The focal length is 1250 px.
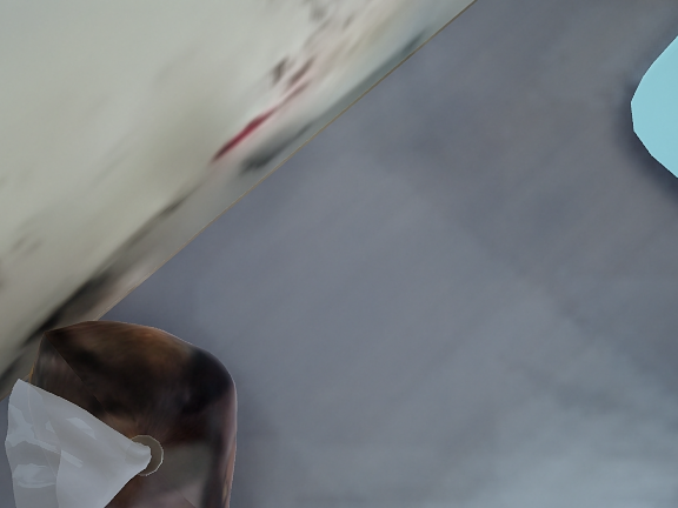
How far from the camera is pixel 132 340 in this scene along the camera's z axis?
389 millimetres

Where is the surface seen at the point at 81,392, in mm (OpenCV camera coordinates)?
(-78, 42, 375)

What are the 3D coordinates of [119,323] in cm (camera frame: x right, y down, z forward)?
(-7.1, 2.3, 40.4)

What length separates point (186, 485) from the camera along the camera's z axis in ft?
1.21

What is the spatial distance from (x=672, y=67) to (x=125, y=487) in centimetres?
25.2

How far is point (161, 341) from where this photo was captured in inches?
15.30

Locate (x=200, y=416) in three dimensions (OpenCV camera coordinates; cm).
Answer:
(-4.1, 4.9, 37.3)

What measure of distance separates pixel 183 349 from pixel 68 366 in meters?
0.04

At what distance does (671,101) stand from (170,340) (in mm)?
206

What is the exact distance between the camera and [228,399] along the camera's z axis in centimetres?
38.8

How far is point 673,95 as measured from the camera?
1.511ft

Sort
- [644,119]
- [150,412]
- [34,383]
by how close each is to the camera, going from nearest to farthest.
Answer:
1. [150,412]
2. [34,383]
3. [644,119]

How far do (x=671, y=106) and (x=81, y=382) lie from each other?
235 millimetres

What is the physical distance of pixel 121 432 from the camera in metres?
0.36

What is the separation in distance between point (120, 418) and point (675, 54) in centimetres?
24.6

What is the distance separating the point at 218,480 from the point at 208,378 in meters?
0.03

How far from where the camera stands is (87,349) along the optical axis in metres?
0.39

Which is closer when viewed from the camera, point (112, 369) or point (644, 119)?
point (112, 369)

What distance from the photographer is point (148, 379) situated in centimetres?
37.4

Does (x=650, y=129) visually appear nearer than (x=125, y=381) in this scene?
No

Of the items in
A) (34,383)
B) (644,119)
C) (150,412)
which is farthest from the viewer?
(644,119)

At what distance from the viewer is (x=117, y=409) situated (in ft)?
1.21

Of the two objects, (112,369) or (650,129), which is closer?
(112,369)
